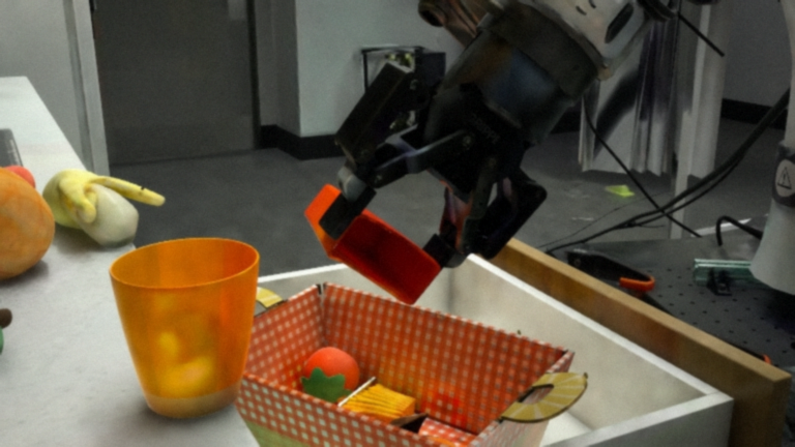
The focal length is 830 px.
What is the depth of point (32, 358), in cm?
51.7
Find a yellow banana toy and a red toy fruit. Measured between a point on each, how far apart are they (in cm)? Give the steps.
Yellow banana toy: pixel (107, 218), depth: about 70.7 cm
Red toy fruit: pixel (326, 380), depth: about 73.8 cm
Gap in the image plane: about 23.4 cm
Depth gap = 73.8 - 70.7 = 3.1 cm
Distance = sqrt(gap in the image plane^2 + depth gap^2) = sqrt(23.4^2 + 3.1^2) = 23.6 cm
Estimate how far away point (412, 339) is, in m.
0.74
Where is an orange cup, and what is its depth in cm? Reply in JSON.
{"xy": [190, 315], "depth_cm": 41.8}
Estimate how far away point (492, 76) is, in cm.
46.9
